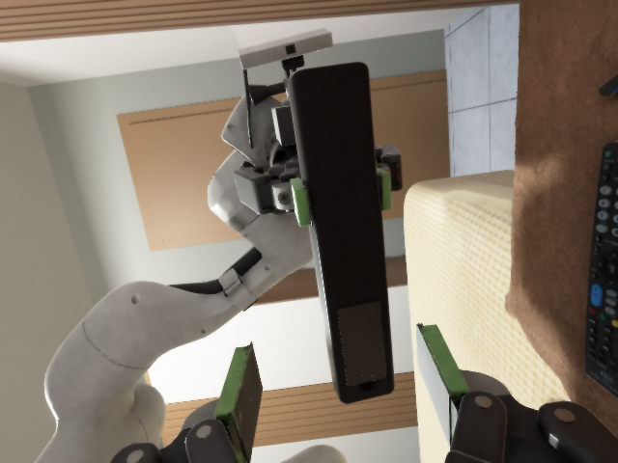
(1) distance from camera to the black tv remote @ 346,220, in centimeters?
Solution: Estimated at 21.3 centimeters.
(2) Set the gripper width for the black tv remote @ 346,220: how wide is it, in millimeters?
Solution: 45 millimeters, roughly.
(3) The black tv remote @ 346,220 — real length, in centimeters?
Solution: About 22.5 centimeters, I think.
